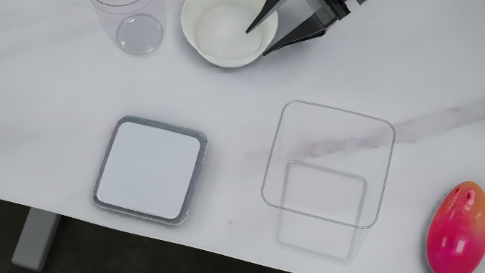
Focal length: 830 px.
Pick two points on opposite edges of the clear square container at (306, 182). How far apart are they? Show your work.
Real size: about 12.1 cm
Opposite edges: (266, 168), (382, 197)
Size in pixels = sqrt((382 - 266)^2 + (197 - 168)^2) = 120 px
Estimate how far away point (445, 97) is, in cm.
102.2
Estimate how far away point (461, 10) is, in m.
1.059
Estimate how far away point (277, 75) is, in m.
1.043
